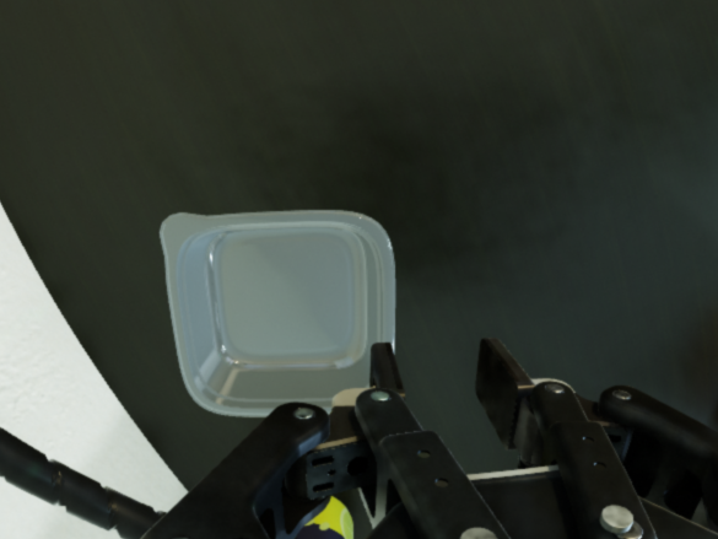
Q: Along the viewing direction, how far away is the surface at (231, 117)?
A) 54 inches B) 28 inches C) 15 inches D) 8 inches
A: D)
Q: What distance is the surface at (390, 231) from the camera at?
A) 9 inches B) 15 inches C) 5 inches D) 25 inches
A: A)
Q: Can you measure the surface at (231, 117) to the surface at (646, 62)?
A) 12 inches B) 8 inches
A: B)
Q: Estimate the distance that separates the surface at (524, 263) and the surface at (669, 150). No need to be exact.
A: 4 inches
Q: how far away is the surface at (390, 231) from the surface at (6, 240)
A) 13 inches B) 8 inches
A: B)
Q: What's the depth of the surface at (549, 323) in this frame?
A) 9 inches B) 4 inches C) 19 inches D) 2 inches
A: A)
